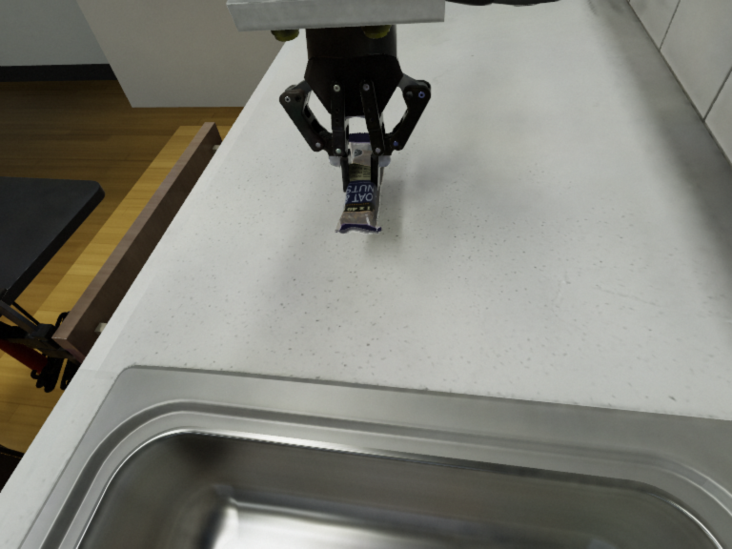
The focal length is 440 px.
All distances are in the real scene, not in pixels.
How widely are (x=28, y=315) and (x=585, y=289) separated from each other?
62.1cm

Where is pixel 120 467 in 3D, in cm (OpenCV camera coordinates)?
(-18.7, 14.7, 33.5)

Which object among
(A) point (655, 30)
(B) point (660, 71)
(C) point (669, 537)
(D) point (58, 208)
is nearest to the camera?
(C) point (669, 537)

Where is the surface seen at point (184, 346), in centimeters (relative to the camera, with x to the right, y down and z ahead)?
(-16.4, 6.5, 39.7)

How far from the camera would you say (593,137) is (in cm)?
54.8

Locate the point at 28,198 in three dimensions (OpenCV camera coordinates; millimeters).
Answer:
(-432, -97, 561)

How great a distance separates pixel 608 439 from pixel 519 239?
206mm

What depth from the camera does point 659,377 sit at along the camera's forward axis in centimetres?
33.9

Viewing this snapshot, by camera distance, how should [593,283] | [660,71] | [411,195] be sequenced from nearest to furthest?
1. [593,283]
2. [411,195]
3. [660,71]

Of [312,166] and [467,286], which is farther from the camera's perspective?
[312,166]

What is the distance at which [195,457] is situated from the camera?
37.8 cm

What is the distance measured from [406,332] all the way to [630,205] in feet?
0.94

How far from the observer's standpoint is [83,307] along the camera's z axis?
49.6cm

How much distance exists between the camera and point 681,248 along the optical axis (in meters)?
0.42

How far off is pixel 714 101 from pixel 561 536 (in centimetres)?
52.2

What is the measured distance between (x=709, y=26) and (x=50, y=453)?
2.732 ft

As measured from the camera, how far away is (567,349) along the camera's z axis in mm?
362

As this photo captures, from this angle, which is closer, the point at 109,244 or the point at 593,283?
the point at 593,283

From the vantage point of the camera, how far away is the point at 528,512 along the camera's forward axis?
13.97 inches

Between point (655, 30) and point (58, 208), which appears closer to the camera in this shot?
point (58, 208)

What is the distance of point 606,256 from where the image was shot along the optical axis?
422 millimetres

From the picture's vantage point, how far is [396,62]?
362 millimetres

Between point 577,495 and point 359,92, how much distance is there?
0.36 meters
